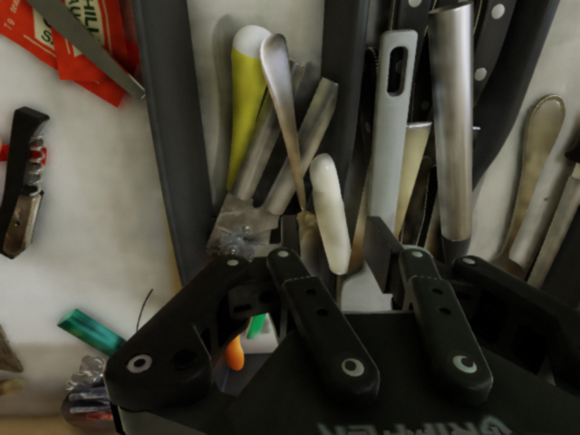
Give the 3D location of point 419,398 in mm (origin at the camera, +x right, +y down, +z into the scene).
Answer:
(28, 40, 74)

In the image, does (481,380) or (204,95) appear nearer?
(481,380)

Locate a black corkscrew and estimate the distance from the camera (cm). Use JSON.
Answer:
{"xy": [21, 236], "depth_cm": 26.0}

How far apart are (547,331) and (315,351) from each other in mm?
72

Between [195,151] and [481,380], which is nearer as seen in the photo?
[481,380]

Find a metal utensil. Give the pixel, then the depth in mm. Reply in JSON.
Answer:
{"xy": [549, 113], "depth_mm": 238}

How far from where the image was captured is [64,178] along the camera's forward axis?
257 mm

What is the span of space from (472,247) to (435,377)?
0.266 metres

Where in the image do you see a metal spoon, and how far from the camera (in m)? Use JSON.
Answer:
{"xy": [270, 59], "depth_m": 0.183}

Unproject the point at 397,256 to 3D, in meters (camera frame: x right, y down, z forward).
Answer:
(0.043, 0.016, 0.136)

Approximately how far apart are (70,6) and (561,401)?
27.5 centimetres

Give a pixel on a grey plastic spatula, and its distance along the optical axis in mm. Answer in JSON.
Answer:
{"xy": [385, 150], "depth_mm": 214}

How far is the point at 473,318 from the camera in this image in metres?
0.129

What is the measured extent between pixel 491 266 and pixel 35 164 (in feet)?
0.961

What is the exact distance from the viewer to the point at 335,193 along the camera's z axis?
9.69 inches

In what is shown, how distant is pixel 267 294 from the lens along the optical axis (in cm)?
12.2

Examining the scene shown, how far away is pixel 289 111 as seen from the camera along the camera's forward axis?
0.203 m

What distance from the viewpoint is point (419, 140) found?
226 millimetres

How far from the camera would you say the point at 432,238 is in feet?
0.925

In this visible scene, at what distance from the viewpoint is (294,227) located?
151mm

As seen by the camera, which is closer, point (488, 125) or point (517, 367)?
point (517, 367)
